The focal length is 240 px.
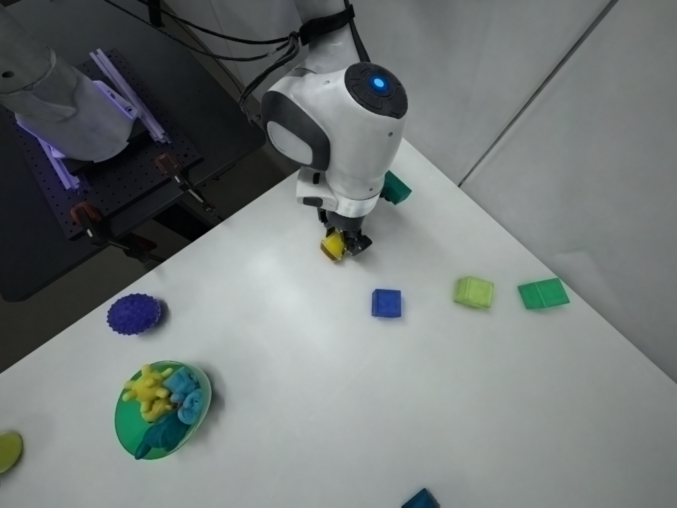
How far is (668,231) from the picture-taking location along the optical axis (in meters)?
0.362

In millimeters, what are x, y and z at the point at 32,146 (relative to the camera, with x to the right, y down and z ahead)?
(-695, -244, 541)

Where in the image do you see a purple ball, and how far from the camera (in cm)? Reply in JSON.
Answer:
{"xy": [131, 316], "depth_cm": 46.8}

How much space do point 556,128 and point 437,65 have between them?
0.252m

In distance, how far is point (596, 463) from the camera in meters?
0.457

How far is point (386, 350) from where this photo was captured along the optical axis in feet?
1.703

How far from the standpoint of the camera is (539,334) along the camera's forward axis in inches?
20.71

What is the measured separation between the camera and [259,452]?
467 mm

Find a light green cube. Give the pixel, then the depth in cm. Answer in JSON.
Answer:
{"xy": [479, 290], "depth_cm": 50.1}

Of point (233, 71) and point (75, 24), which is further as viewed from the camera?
point (233, 71)

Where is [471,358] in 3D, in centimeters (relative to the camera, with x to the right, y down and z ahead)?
(28.6, 22.5, 51.3)

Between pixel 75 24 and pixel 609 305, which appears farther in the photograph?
pixel 75 24

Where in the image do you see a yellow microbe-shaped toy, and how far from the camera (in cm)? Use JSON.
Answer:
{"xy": [142, 388], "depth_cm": 40.7}

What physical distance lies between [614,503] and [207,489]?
0.755 meters

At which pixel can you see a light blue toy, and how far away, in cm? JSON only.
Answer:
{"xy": [173, 383], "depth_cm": 42.4}

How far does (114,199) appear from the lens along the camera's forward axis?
0.499 meters

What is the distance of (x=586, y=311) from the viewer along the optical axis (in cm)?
54.0

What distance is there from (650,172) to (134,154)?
92.3 cm

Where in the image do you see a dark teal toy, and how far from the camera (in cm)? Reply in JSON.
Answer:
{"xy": [164, 437], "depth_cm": 39.0}

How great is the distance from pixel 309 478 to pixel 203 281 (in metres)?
0.462

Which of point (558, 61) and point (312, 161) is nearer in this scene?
point (312, 161)

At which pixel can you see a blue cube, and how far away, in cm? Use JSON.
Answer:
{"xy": [391, 303], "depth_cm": 49.5}

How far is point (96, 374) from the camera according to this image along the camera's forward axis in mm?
510
